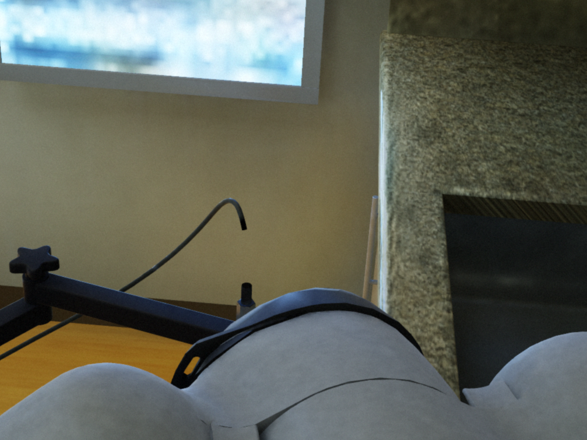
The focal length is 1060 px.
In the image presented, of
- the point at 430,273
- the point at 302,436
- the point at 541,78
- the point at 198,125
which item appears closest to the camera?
the point at 302,436

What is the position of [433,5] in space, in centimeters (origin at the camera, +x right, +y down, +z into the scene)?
(29.4, -45.1, 221.8)

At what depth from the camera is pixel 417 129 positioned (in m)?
1.864

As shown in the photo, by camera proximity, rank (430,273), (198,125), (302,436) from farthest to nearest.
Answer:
(198,125) → (430,273) → (302,436)

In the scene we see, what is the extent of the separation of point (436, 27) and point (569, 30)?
0.279 metres

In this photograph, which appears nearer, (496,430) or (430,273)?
(496,430)

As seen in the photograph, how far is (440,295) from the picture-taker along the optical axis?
142.9cm

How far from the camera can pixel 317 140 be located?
2425 mm

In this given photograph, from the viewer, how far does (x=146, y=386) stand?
0.391 m

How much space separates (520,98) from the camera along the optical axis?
78.77 inches

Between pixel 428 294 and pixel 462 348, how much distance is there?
0.262 m

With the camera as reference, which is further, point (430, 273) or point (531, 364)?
point (430, 273)

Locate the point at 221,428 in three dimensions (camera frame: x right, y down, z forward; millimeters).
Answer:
(-27, 79, 400)

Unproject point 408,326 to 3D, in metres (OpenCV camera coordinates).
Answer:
(0.149, 0.137, 1.365)

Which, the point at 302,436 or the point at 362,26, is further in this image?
the point at 362,26

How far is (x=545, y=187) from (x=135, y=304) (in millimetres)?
953

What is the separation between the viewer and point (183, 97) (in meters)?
2.394

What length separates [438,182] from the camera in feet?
5.575

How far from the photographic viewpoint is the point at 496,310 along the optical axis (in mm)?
1748

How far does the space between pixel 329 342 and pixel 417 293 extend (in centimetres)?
100.7

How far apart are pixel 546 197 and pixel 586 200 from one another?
62 mm

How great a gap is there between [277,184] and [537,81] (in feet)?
2.268

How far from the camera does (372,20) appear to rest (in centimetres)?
226.6
